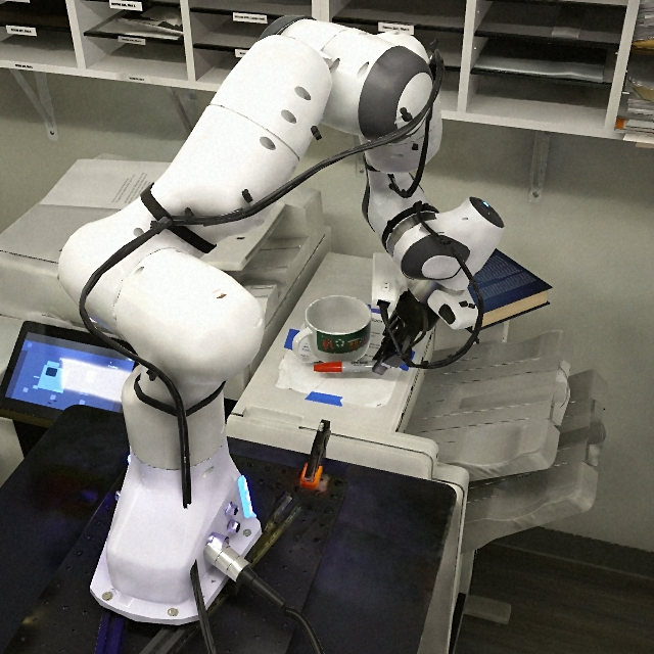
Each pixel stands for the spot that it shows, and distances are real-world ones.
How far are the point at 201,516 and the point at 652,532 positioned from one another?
1.705 meters

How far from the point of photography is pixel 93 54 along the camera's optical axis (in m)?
1.712

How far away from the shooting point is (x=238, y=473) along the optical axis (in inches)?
40.88

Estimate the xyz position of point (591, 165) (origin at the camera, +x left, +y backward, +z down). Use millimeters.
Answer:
(-544, -1809, -334)

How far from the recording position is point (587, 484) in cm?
145.9

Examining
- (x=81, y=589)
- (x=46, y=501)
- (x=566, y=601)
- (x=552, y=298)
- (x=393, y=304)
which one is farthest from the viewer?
(x=566, y=601)

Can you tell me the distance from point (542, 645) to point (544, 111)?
4.622 feet

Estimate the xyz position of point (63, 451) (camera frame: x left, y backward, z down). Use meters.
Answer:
(0.377, -1.258, 0.178)

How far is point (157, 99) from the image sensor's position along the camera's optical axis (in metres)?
2.039

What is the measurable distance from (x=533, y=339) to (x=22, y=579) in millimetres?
1022

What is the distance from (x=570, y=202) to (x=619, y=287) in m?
0.233

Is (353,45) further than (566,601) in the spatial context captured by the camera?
No

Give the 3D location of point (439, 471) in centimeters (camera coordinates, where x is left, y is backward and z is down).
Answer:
(-18.7, -145.1, 23.9)

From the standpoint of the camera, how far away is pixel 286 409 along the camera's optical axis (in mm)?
1500

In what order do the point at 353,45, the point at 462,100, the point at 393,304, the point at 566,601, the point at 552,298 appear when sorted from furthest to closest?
the point at 566,601, the point at 552,298, the point at 462,100, the point at 393,304, the point at 353,45

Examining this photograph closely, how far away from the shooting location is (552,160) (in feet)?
6.003

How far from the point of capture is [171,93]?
6.274ft

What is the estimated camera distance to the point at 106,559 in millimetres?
989

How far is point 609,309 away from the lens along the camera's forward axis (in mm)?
1986

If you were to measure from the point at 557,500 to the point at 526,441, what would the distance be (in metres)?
0.113

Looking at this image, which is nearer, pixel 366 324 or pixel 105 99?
pixel 366 324

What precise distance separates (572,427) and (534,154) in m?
0.589

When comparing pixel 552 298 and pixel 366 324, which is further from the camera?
pixel 552 298
